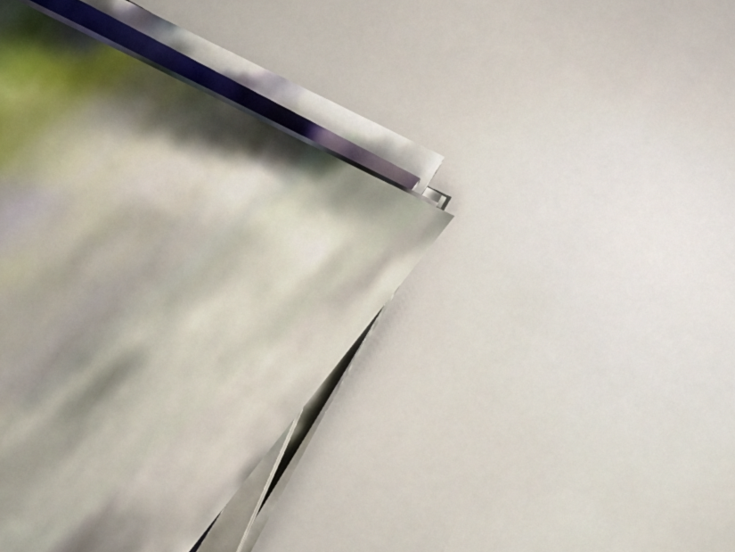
Q: Estimate how far from the lens the spot at (254, 500) is. Report lengths in inches. Return JSON.
A: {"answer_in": 9.4}
Q: Estimate how far from the lens the spot at (421, 303) is. Report lengths in inches. Return JSON.
A: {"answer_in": 12.7}
Q: Estimate how far from the lens the spot at (645, 42) is. Report lengths in inches. Return JSON.
A: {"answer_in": 12.5}
Q: Estimate how far from the lens the spot at (555, 387) is. Report lengths in inches. Return JSON.
A: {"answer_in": 12.6}
Q: Estimate how far from the lens the spot at (293, 185) is. Report lengths in inches. Return JSON.
A: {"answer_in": 7.0}
Q: Estimate how far from the lens the spot at (708, 465) is. Report lengths in inches. Return JSON.
A: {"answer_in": 12.5}
Q: What's the distance between the spot at (421, 303) and the spot at (645, 42)? Report lengths in inches. Return JSON.
A: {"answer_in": 6.9}
